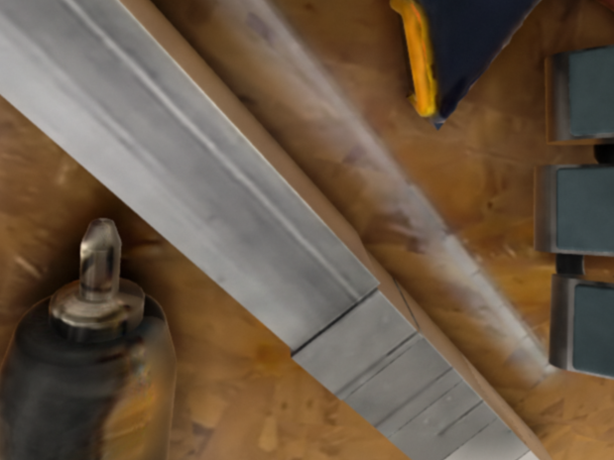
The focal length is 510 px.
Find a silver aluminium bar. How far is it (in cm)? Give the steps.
Position in the image: (214, 164)
Endpoints: (93, 175), (212, 69)
Apparent size = √((212 - 93)² + (175 - 69)²) = 159 px
True size ≈ 4.0 cm
Distance from the camera = focal length × true size / apparent size = 510 × 4.0 / 159 = 12.8 cm
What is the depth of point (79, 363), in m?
0.122
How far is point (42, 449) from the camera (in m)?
0.123
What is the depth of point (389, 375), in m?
0.153
